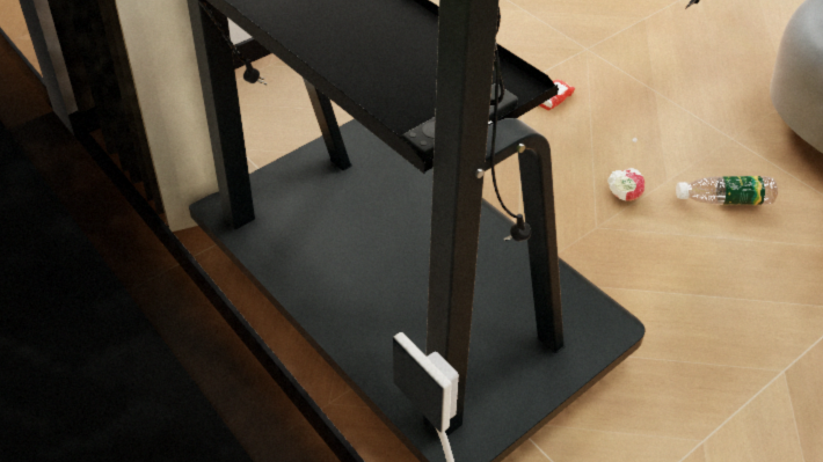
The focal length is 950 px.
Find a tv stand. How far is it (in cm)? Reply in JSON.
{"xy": [351, 217], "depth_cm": 165.4}
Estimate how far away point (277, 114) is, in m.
2.010
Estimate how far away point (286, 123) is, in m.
1.987
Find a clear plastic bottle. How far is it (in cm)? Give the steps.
Location: (744, 184)
Edges: (688, 190), (777, 190)
Apparent span = 777 - 688 = 89 px
True span ≈ 16.1 cm
Distance from the camera = focal length × true span / apparent span = 950 × 16.1 / 89 = 171.9 cm
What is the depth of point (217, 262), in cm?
169.7
